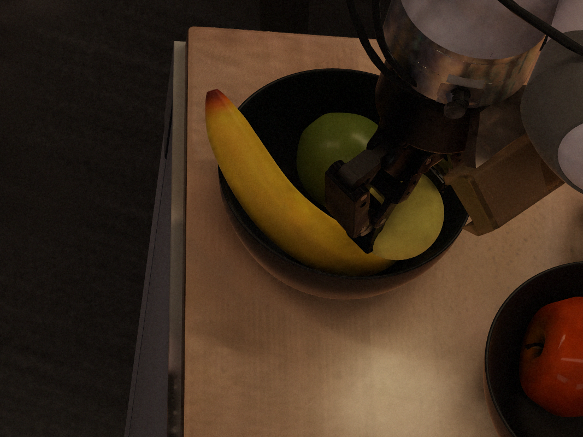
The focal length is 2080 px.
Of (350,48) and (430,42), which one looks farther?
(350,48)

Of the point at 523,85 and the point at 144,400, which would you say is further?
the point at 144,400

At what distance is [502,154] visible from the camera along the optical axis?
115.0cm

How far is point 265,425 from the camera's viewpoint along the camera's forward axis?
132.5cm

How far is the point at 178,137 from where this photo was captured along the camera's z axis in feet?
4.82

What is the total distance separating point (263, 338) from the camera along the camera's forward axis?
4.468ft

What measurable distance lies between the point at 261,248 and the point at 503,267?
0.613 feet

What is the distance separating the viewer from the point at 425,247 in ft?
4.31

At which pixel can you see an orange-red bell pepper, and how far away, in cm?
(558,342), 130.5 cm

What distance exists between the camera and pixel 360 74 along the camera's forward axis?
1.42m

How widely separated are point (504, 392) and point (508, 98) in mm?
247

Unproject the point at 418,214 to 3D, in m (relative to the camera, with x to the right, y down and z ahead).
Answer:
(0.079, -0.002, 1.298)

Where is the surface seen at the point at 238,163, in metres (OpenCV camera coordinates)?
(-0.034, -0.035, 1.330)

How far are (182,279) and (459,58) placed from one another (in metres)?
0.34

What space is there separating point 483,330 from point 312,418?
0.14m

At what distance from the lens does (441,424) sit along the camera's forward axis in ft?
4.41

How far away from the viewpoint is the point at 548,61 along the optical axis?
1037 millimetres

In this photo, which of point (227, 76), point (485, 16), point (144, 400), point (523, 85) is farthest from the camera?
point (144, 400)
